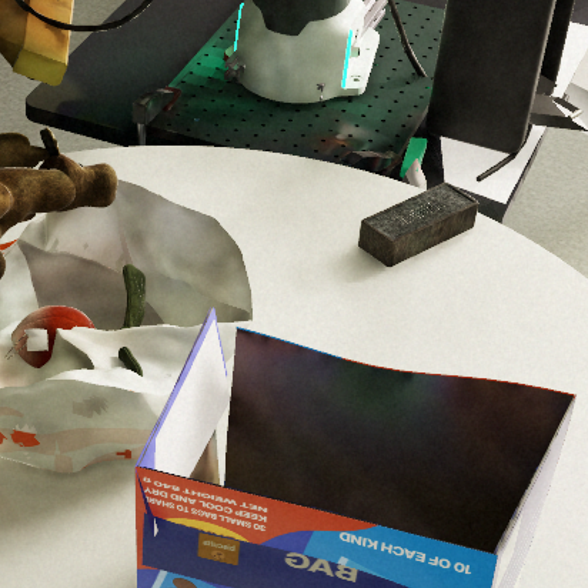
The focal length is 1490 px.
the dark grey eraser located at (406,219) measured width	6 centimetres.
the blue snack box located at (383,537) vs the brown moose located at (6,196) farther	The brown moose.
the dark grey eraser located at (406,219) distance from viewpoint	151 centimetres.
